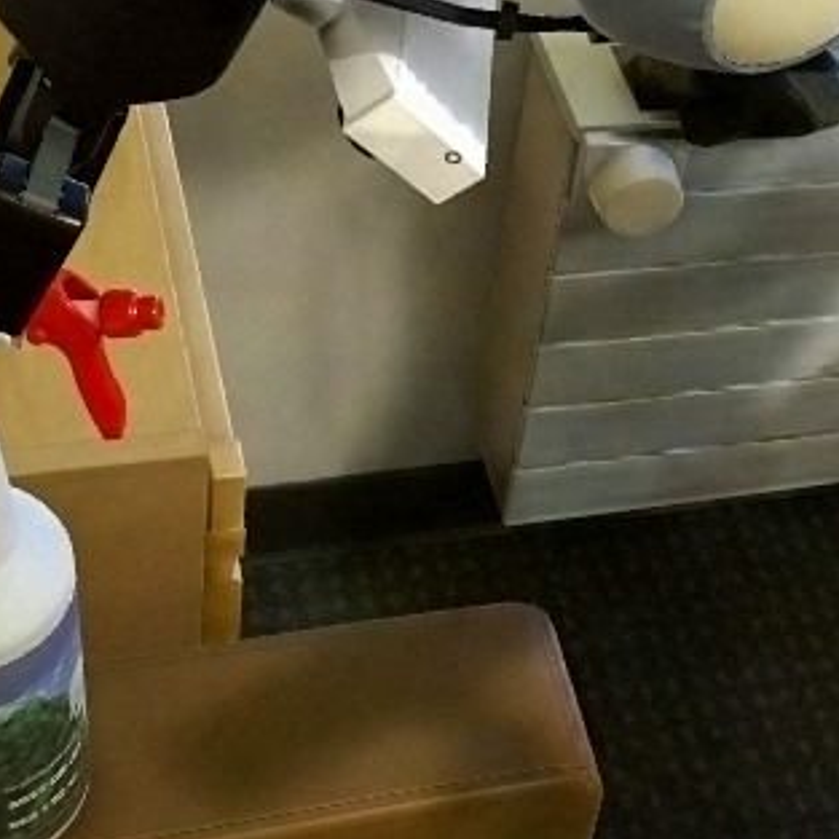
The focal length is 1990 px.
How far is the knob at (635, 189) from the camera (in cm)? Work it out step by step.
Physical size ≈ 6.7 cm
Edges: (616, 150), (657, 232)
Apparent size = √((657 - 616)² + (232 - 150)²) = 92 px
Depth = focal length · physical size / apparent size = 1990 · 6.7 / 92 = 144.9 cm
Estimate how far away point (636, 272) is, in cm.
151.4
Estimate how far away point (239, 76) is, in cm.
143.4
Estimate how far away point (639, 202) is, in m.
1.395
